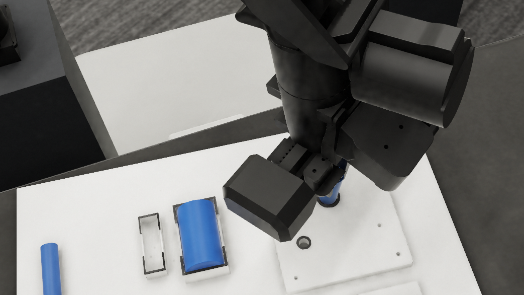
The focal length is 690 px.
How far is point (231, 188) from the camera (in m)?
0.494
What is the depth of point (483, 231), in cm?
61.5
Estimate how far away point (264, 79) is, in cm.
136.4
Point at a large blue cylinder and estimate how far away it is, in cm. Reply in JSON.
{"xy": [202, 250], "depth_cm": 56.9}
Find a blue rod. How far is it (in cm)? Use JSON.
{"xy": [50, 264], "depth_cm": 58.4}
